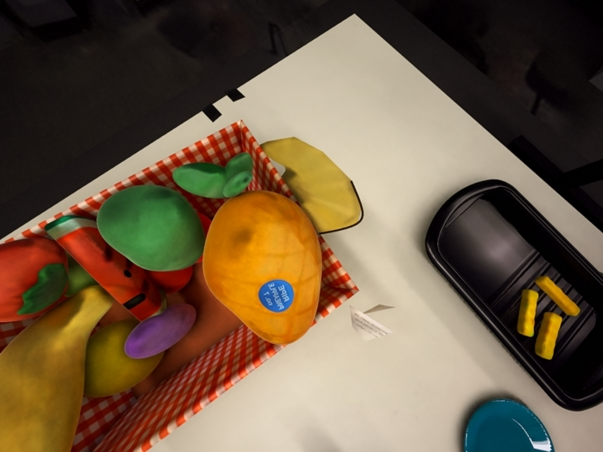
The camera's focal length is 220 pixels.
**Which of the yellow chip located at [526, 323] and the plush plum located at [164, 326] is the camera farther from?**
The yellow chip

**Could you check if point [166, 63] is closer to the camera than 200 cm? Answer yes or no.**
Yes

**Camera-to-point [404, 229] range, in centimetres?**
28.4 cm

**I need to know: is the watermelon slice located at [94, 250] nearer the camera than the plush pineapple located at [272, 233] is? Answer yes or no.**
No

**At what distance from the camera does point [250, 123] appear, in centimetres?**
30.5 cm

**which is nearer, point [428, 349] or point [553, 177]**
Point [428, 349]

**Depth estimate for point [561, 348], please. Measure in centimetres.**
25.7 cm

